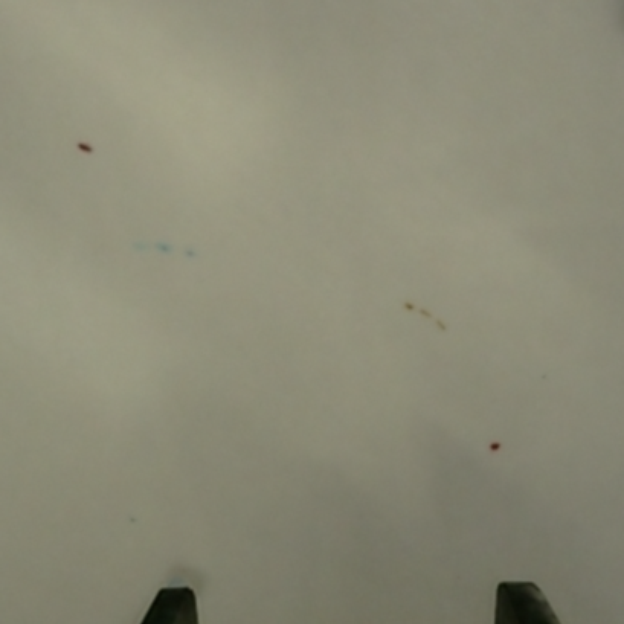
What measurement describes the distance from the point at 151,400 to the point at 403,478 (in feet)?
0.251

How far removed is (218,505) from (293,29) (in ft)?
0.454

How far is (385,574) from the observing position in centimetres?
21.0

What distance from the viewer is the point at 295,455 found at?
19.6 centimetres

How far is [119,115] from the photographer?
0.532 feet

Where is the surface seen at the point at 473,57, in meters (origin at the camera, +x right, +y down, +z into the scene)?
(0.038, -0.060, 0.149)

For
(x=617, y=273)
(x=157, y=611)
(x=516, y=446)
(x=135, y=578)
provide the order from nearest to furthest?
(x=157, y=611) → (x=617, y=273) → (x=516, y=446) → (x=135, y=578)

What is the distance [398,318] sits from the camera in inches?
6.94

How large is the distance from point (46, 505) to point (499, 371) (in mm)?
143

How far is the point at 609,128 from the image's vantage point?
6.00 inches

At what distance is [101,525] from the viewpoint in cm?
21.1

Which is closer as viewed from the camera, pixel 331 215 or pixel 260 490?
pixel 331 215

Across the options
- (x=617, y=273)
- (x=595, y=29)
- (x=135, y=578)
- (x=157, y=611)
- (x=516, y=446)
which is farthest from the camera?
(x=135, y=578)

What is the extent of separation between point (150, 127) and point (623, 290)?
12.9 cm

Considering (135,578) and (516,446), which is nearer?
(516,446)

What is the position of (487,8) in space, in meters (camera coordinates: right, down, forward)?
(0.041, -0.070, 0.145)

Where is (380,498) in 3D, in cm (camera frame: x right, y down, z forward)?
(2.1, 5.5, 19.9)

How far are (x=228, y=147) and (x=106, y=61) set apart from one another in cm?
3.5

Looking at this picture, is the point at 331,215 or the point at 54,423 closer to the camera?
the point at 331,215

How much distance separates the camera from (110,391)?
0.632ft

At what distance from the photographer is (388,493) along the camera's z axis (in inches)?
7.80

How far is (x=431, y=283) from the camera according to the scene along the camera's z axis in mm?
172

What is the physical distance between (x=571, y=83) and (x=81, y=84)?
11.9 cm
